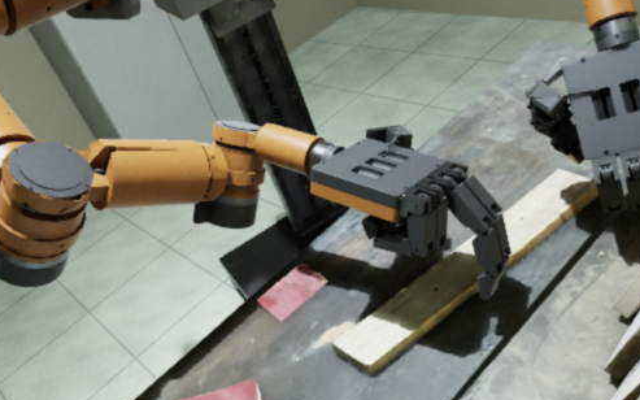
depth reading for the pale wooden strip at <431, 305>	0.801 metres
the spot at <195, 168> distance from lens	0.784 metres
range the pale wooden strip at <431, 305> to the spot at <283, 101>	0.785 metres
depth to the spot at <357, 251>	0.953 metres
